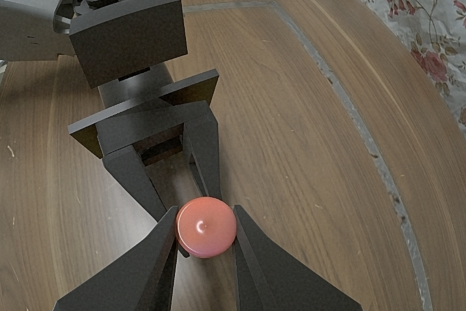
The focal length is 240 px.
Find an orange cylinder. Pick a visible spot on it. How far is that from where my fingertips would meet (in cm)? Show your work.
Where the fingertips would meet: at (205, 215), depth ≈ 11.1 cm
Orange cylinder: at (201, 226), depth ≈ 9.5 cm
Forward = object depth - fingertip depth = 9.5 - 11.1 = -1.6 cm
Right of the fingertips ≈ -0.1 cm
Down from the fingertips ≈ -0.1 cm
Straight-line distance = √(forward² + right² + down²) = √((-1.6)² + (-0.1)² + (-0.1)²) = 1.6 cm
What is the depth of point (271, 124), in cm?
24.4
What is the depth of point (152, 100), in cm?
14.2
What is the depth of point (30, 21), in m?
0.137
